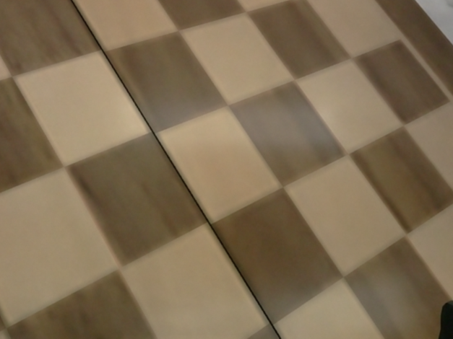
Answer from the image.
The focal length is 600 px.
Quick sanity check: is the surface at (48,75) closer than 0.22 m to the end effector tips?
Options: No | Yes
Yes
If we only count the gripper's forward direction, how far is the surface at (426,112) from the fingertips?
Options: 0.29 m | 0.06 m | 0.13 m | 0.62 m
0.13 m
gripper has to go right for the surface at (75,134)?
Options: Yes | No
No
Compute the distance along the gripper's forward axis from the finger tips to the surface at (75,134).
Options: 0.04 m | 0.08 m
0.08 m
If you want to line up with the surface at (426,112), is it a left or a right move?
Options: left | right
right
